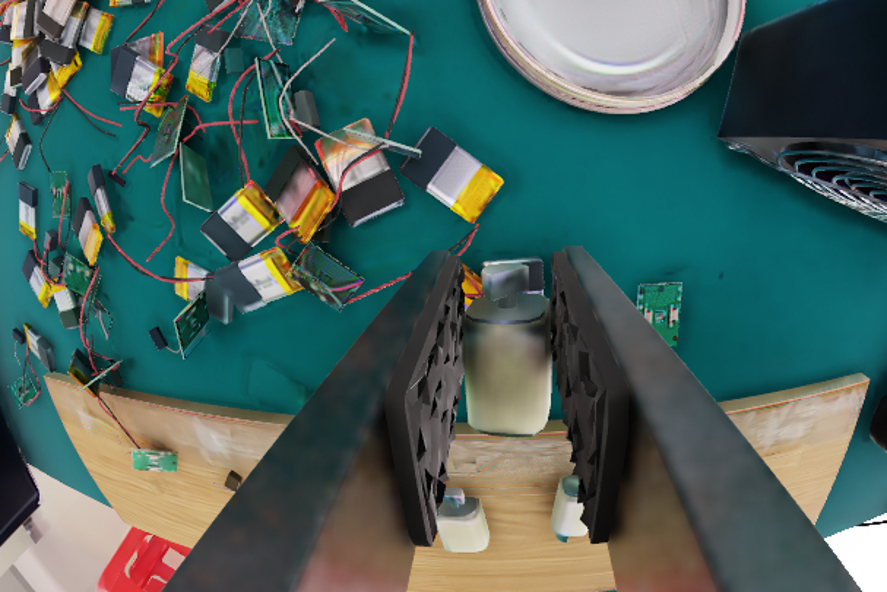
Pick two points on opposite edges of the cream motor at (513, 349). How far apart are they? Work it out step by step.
True span ≈ 1.6 cm
Edges: (463, 351), (550, 349)
Apparent span = √((550 − 463)² + (351 − 349)²) = 87 px
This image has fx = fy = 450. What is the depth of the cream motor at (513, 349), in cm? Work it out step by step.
Distance = focal length × true span ÷ apparent span = 450 × 1.6 ÷ 87 = 8.3 cm
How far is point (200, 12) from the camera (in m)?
0.139
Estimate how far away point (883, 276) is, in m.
0.153
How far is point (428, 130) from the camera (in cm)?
14.5
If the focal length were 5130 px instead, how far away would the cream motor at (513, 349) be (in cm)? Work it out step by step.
Distance = focal length × true span ÷ apparent span = 5130 × 1.6 ÷ 87 = 94.3 cm
